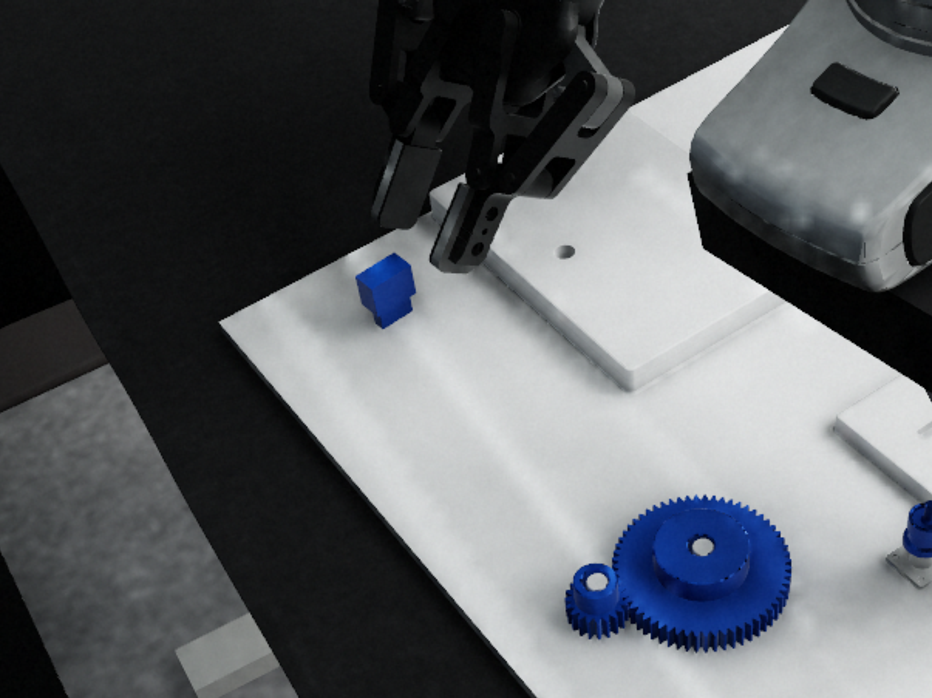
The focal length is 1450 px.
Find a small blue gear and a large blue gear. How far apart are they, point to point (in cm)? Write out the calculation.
Small blue gear: pixel (595, 616), depth ≈ 50.6 cm
Large blue gear: pixel (685, 599), depth ≈ 50.6 cm
Difference across the image ≈ 3.2 cm
Depth difference = 50.6 - 50.6 = 0.0 cm
Straight-line distance = √(difference across the image² + depth difference²) = √(3.2² + 0.0²) = 3.2 cm
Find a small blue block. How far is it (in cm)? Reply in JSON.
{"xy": [382, 286], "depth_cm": 60.9}
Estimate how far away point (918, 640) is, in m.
0.495
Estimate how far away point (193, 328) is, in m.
0.654
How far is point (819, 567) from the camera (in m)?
0.520
